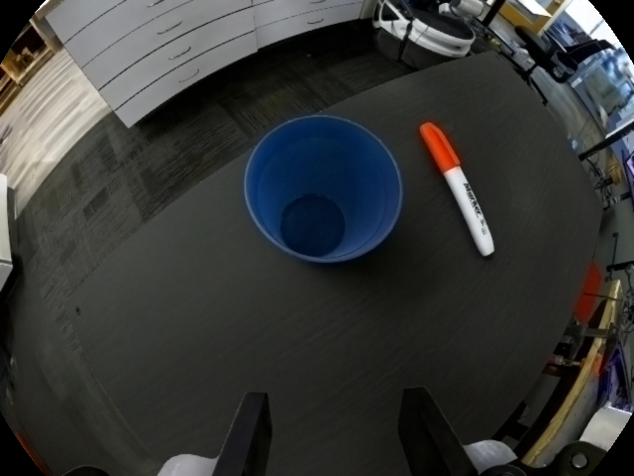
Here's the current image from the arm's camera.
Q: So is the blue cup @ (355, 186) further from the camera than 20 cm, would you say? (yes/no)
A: no
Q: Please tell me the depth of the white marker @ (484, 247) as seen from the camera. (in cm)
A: Depth: 18.8 cm.
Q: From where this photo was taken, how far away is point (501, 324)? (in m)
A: Somewhere near 0.188 m.
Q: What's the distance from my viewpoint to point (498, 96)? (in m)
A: I'd estimate 0.258 m.
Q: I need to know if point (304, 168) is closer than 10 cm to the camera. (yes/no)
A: no
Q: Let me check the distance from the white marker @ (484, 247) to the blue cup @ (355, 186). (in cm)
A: My estimate is 13.6 cm.
